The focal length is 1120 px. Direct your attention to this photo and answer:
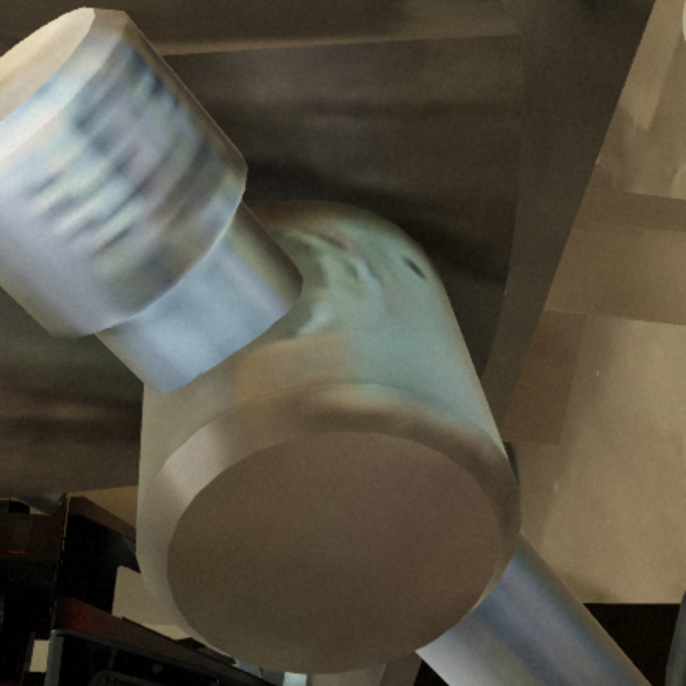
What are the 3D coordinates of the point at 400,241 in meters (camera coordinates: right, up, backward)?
(0.007, 0.012, -0.127)

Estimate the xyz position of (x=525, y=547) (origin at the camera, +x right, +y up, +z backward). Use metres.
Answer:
(0.022, -0.024, -0.137)

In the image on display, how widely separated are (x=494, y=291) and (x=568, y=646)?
1.73 inches

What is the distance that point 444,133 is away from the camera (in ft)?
0.443

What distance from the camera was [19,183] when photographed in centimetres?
9.0

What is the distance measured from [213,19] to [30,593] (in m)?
0.237

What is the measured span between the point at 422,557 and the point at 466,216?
46 mm

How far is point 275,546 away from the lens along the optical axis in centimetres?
10.5

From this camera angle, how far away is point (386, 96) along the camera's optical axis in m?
0.133

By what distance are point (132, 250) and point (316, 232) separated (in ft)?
0.100

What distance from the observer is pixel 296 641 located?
0.370 feet

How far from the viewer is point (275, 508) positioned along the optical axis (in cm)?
10.2

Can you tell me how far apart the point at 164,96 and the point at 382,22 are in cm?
5.2

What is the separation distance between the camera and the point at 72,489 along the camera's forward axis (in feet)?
0.517

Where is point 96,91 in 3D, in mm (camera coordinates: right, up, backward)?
(-20, 21, -90)

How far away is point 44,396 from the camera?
14.2 cm

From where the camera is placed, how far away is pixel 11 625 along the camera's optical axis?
0.330 meters
